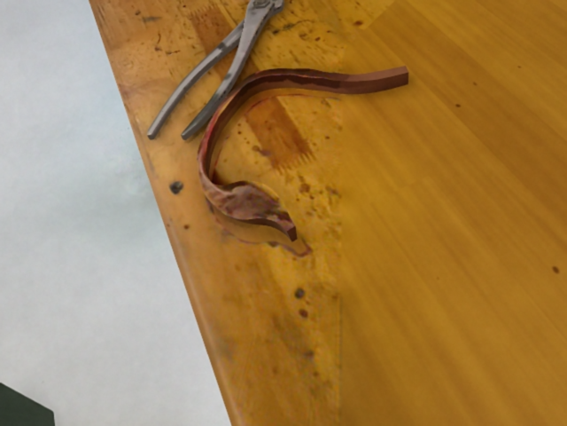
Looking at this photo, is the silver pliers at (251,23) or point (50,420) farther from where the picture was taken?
Point (50,420).
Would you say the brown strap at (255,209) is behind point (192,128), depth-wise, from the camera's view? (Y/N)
N.
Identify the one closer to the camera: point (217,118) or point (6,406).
Point (217,118).
